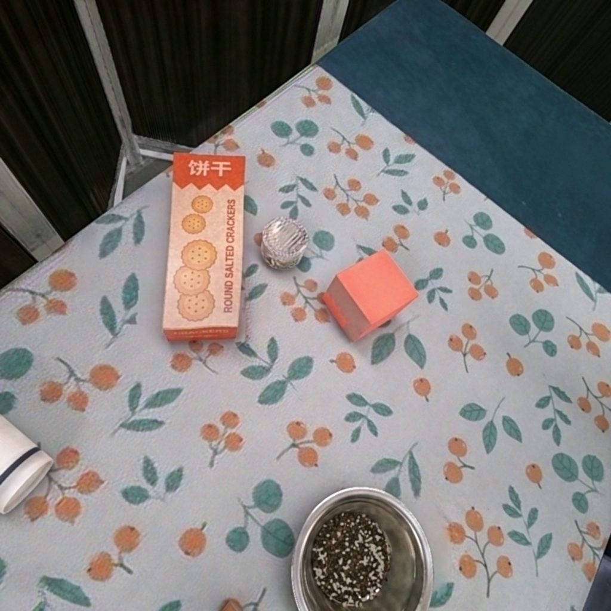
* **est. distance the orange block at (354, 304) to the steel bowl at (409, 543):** 9.6 inches
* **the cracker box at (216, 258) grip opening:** 3.1 inches
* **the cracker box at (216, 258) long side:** 8.8 inches
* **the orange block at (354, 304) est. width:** 3.8 inches
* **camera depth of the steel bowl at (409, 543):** 15.3 inches
